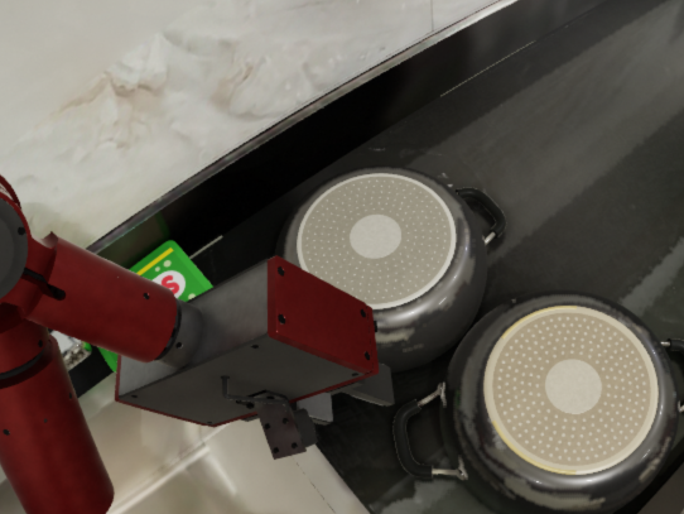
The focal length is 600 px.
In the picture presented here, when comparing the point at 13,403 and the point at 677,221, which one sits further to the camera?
the point at 677,221

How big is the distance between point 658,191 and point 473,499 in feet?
1.452

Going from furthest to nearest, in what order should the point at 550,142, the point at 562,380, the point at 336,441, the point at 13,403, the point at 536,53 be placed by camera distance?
1. the point at 536,53
2. the point at 550,142
3. the point at 336,441
4. the point at 562,380
5. the point at 13,403

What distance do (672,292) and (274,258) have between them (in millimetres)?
508

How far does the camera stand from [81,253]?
271 mm

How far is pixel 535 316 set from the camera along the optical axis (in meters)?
0.531

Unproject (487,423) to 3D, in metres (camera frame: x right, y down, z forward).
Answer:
(0.123, 0.145, 0.489)

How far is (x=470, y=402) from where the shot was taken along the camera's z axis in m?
0.505

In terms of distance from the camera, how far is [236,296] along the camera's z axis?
0.310 meters

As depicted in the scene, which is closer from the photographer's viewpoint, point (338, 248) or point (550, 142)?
point (338, 248)

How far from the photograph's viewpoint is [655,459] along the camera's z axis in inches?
17.85

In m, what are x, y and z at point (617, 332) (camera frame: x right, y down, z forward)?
(0.254, 0.073, 0.508)

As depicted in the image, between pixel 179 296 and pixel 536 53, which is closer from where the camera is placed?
pixel 179 296

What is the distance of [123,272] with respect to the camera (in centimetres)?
28.8

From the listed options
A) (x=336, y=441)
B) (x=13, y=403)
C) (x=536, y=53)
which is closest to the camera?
(x=13, y=403)

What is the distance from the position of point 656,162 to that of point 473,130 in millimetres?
250

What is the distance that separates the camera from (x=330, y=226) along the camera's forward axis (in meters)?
0.608

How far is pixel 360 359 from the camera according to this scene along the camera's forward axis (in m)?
0.326

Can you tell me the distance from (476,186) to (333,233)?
0.707 feet

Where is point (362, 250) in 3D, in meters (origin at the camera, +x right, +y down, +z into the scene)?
(0.021, -0.006, 0.588)

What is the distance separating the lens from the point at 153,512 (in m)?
0.786

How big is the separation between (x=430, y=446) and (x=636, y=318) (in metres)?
0.237

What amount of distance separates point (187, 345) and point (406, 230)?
12.87 inches
